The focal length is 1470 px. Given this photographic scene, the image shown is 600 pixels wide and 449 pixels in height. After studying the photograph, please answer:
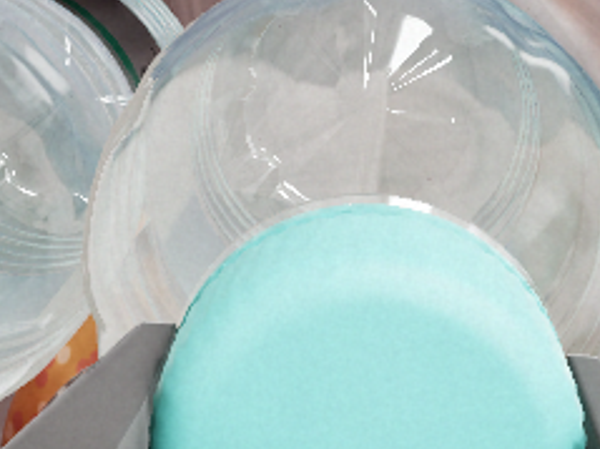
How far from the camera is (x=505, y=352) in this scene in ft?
0.320

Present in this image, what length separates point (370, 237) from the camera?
10.2 cm

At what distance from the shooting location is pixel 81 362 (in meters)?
0.246

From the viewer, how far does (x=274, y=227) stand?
0.368ft

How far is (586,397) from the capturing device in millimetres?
104

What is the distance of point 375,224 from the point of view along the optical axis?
0.347 feet

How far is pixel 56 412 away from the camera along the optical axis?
0.312 feet
